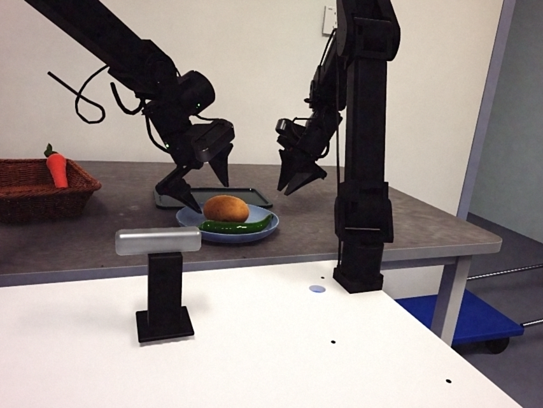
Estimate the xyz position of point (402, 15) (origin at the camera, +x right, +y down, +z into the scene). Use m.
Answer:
(0.475, -0.681, 1.502)

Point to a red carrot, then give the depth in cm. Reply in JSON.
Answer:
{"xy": [56, 167], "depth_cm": 95.1}

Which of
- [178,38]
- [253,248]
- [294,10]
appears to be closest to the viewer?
[253,248]

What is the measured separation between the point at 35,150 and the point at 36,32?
0.328 meters

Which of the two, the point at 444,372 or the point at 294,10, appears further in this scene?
the point at 294,10

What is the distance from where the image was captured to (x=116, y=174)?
3.867ft

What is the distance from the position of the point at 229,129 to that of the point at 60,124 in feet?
2.696

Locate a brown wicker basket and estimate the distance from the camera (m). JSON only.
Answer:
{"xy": [33, 180], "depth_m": 0.980}

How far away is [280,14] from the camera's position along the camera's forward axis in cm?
136.5

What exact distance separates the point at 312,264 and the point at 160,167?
2.496 feet

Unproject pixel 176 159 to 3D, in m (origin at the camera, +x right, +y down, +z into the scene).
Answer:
(-0.159, -0.074, 0.713)

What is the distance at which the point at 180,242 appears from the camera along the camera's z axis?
1.533ft

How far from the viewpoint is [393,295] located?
1.889 meters

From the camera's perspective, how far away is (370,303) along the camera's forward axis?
59.3 centimetres

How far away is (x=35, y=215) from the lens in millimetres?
785

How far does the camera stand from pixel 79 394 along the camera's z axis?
1.278 feet

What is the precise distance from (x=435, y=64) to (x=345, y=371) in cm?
147.5

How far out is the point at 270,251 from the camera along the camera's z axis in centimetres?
74.5

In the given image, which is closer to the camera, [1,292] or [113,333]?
[113,333]
